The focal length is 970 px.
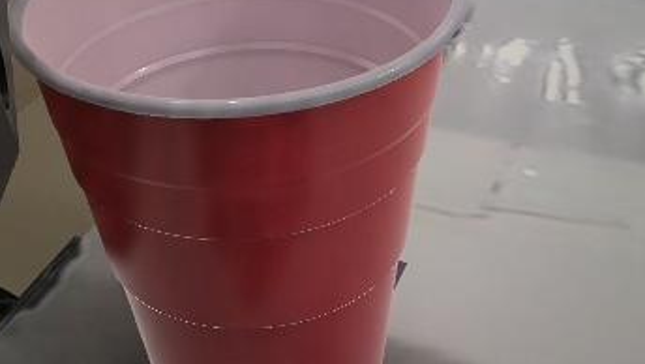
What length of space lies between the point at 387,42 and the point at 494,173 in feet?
0.38

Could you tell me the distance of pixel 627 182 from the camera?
32.8 cm

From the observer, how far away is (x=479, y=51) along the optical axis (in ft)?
1.33

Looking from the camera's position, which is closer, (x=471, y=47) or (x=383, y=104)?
(x=383, y=104)

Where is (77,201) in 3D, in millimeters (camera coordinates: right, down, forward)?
(-397, 31, 1595)

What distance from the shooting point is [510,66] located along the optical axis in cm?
39.4

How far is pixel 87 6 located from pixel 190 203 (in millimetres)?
67

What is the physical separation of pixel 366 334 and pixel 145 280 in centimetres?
5.4

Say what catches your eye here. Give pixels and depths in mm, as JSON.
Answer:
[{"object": "red cup", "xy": [244, 117], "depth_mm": 165}]

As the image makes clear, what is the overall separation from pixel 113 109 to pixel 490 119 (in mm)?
217

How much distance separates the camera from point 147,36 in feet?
0.78

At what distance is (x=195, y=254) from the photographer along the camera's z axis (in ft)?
0.63

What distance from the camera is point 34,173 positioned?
1664 millimetres

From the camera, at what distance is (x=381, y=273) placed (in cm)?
21.4

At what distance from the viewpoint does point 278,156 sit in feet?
0.57

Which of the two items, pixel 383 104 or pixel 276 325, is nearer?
pixel 383 104

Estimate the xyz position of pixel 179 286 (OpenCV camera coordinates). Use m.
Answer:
(-0.029, 0.021, 0.200)
